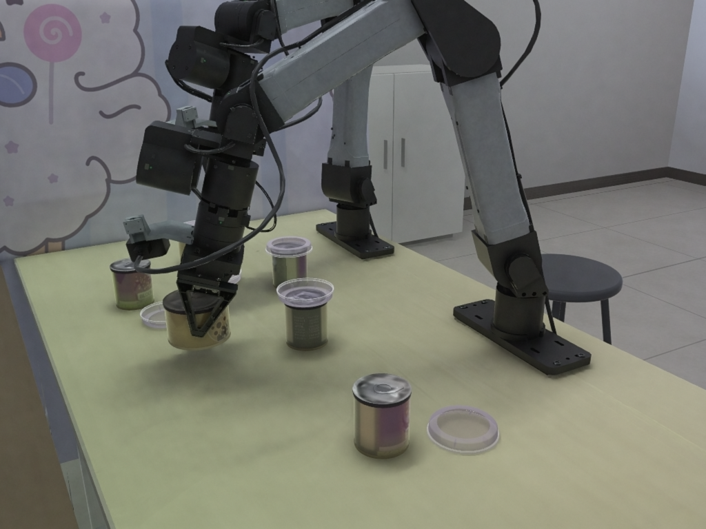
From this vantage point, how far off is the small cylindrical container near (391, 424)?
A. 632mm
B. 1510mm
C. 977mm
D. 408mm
A.
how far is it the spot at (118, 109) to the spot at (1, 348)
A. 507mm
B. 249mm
A.
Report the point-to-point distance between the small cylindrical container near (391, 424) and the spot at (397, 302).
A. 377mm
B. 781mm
A.
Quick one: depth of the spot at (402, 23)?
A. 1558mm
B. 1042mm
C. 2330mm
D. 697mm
D.
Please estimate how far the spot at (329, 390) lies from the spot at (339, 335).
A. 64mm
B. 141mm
B.
